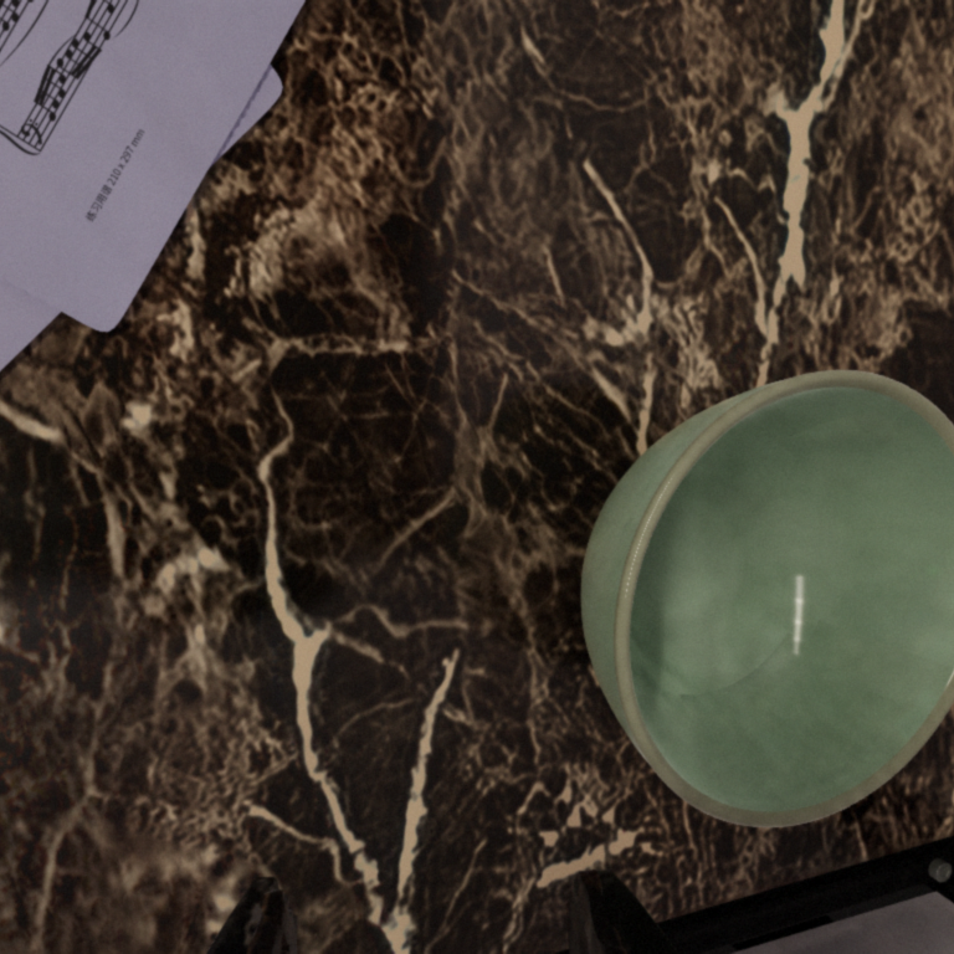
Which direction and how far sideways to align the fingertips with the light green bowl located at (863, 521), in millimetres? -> 134 mm to the right.
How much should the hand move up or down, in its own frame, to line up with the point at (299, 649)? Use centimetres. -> Go 3.2 cm down.
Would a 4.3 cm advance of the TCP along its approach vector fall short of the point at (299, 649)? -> Yes.
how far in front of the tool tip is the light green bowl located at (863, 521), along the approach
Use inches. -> Still 4.7 in.
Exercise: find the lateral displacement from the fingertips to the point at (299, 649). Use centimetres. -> Best guess: 3.5 cm to the left.
